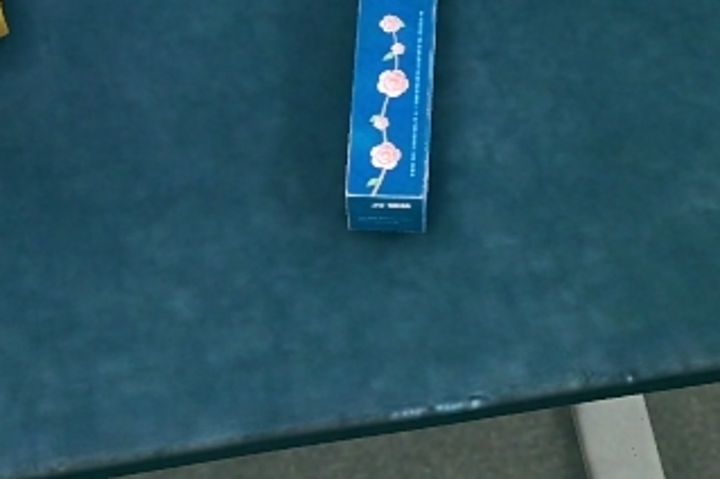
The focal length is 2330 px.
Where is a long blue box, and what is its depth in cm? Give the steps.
Pixel: (382, 105)
Edge pixels: (354, 74), (432, 78)
Apparent span = sqrt((432 - 354)**2 + (78 - 74)**2) = 78 px
Physical span ~ 5.1 cm
Depth = focal length * physical span / apparent span = 2330 * 5.1 / 78 = 152.3 cm
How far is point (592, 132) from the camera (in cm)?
155.3
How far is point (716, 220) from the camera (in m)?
1.512
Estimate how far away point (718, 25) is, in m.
1.584
